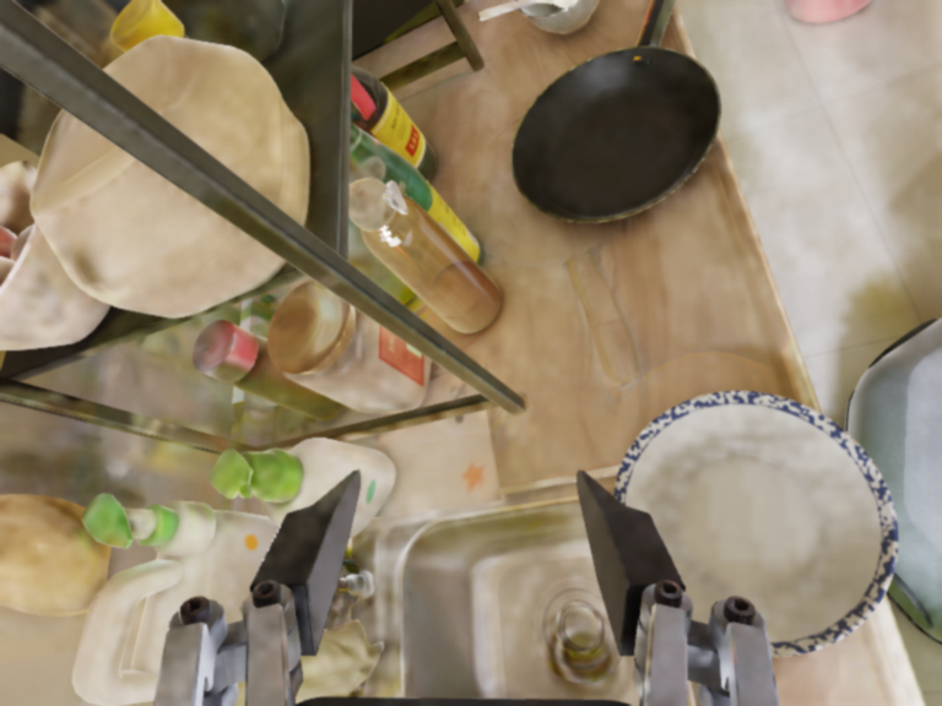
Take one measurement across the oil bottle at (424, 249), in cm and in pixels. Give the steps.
Real size ≈ 6.1 cm
Edges: (397, 277), (443, 230)
Size in the image = sqrt((443 - 397)^2 + (277 - 230)^2) = 66 px
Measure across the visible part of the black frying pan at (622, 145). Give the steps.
Real size ≈ 21.9 cm
Edges: (530, 204), (701, 64)
Size in the image = sqrt((701 - 530)^2 + (204 - 64)^2) = 221 px
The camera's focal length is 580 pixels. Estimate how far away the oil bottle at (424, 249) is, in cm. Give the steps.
Depth = focal length * real size / size in the image = 580 * 6.1 / 66 = 53.6 cm
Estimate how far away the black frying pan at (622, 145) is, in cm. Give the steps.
Depth = focal length * real size / size in the image = 580 * 21.9 / 221 = 57.5 cm
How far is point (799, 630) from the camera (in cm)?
38.9
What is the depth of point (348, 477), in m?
0.17
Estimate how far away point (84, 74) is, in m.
0.20
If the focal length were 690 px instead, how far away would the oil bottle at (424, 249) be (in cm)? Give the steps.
Depth = focal length * real size / size in the image = 690 * 6.1 / 66 = 63.8 cm
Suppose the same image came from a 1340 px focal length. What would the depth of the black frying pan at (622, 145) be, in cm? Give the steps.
Depth = focal length * real size / size in the image = 1340 * 21.9 / 221 = 132.8 cm
